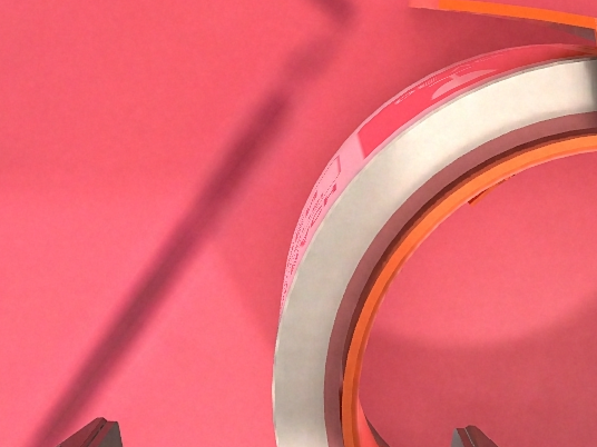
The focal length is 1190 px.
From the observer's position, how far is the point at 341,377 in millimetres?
207

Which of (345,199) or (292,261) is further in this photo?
(292,261)

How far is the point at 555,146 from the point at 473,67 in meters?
0.036

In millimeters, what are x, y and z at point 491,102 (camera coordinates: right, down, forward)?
(27, -17, 163)

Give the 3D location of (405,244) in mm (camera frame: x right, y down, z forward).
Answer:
(15, 3, 160)

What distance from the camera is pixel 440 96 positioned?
0.173m

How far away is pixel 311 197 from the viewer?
0.207 metres

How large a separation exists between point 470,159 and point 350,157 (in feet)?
0.092

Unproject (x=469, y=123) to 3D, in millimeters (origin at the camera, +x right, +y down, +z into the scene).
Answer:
(24, -14, 163)

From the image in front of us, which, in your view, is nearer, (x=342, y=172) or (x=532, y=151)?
(x=532, y=151)

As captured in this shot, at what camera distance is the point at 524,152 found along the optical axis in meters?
0.161

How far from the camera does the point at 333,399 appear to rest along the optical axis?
0.560ft

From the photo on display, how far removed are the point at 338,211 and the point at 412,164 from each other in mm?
12

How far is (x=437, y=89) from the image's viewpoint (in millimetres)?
183

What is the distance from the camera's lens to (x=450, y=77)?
0.623 feet

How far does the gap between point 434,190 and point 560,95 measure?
2.2cm

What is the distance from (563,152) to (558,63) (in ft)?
0.042

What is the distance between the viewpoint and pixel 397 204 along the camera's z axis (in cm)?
16.5

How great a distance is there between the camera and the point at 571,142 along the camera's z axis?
15.7 centimetres
